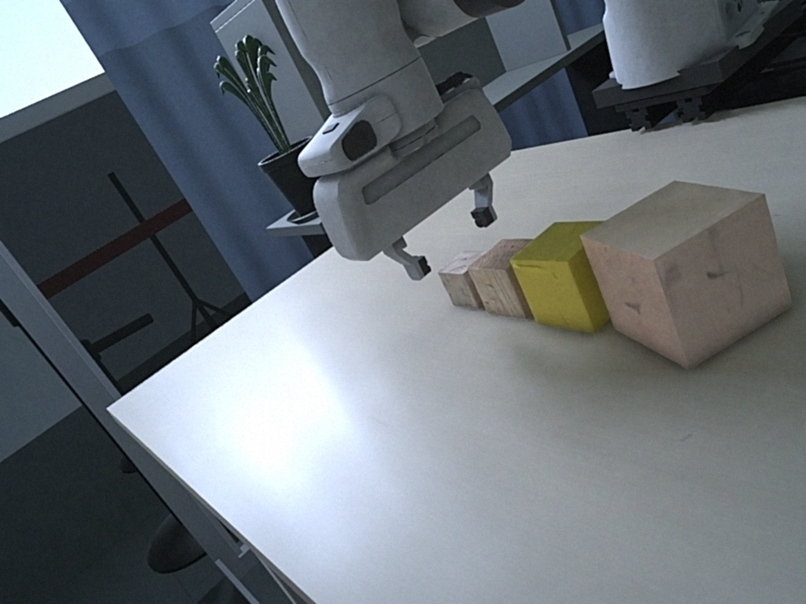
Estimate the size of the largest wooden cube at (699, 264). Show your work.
Physical size ≈ 11.7 cm
Edge pixels: (610, 316), (772, 223)
Size in pixels = √((772 - 610)² + (316 - 223)²) = 187 px
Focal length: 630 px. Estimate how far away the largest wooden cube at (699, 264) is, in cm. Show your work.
Depth = focal length × physical size / size in pixels = 630 × 11.7 / 187 = 39.4 cm
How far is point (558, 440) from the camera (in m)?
0.388
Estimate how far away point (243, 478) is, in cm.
51.8
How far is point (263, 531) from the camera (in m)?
0.444
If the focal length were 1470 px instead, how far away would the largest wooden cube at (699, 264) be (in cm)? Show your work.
Depth = focal length × physical size / size in pixels = 1470 × 11.7 / 187 = 92.0 cm
